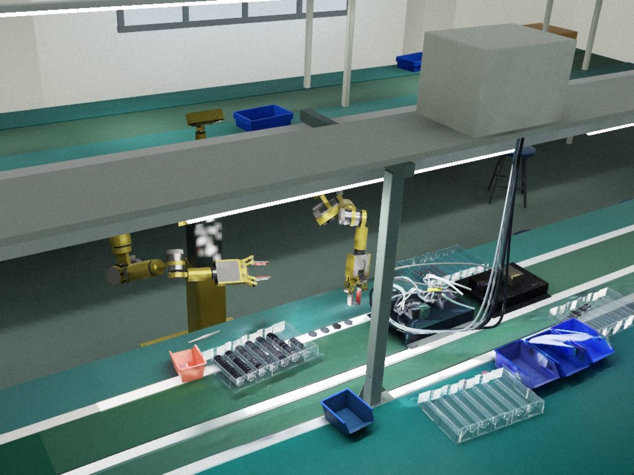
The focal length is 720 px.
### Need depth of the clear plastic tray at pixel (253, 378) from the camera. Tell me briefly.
2.57 meters, roughly.

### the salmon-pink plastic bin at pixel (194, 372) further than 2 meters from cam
Yes

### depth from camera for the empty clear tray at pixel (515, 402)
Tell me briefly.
It's 2.53 meters away.

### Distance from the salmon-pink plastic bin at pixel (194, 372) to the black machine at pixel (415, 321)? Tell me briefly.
Around 0.89 meters.

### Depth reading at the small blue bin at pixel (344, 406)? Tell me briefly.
2.48 meters from the camera.

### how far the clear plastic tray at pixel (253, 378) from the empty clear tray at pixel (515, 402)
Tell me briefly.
Straight line: 0.92 meters.

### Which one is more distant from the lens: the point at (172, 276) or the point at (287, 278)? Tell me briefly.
The point at (287, 278) is more distant.

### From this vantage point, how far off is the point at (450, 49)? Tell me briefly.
Roughly 2.21 meters.

